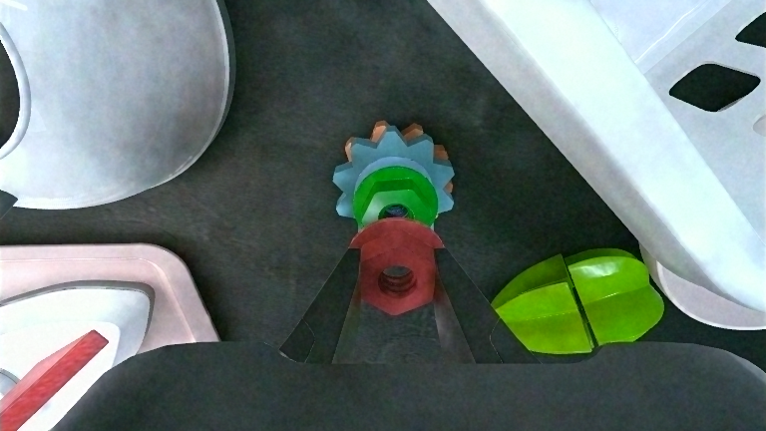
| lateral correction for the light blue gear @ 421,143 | Right. |
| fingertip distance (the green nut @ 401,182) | 3 cm. |
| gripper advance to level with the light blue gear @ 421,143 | 5 cm. |
